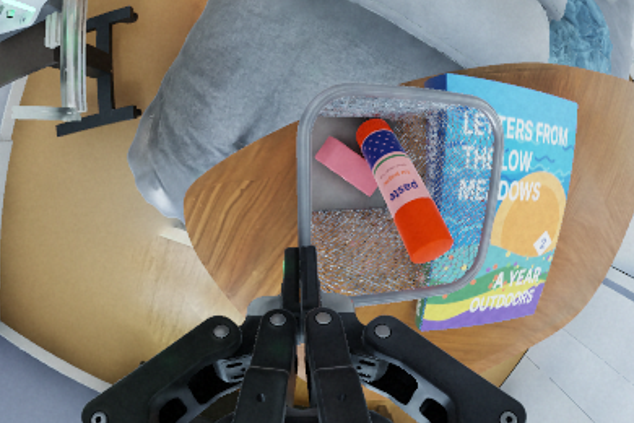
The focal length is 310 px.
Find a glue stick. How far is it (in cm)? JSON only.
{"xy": [405, 199], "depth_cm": 17.3}
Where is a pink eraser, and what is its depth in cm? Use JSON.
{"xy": [330, 156], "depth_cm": 22.6}
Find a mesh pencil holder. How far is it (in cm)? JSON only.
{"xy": [334, 121], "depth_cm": 22.7}
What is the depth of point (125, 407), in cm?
6.5
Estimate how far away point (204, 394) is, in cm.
9.4
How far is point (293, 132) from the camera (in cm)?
24.5
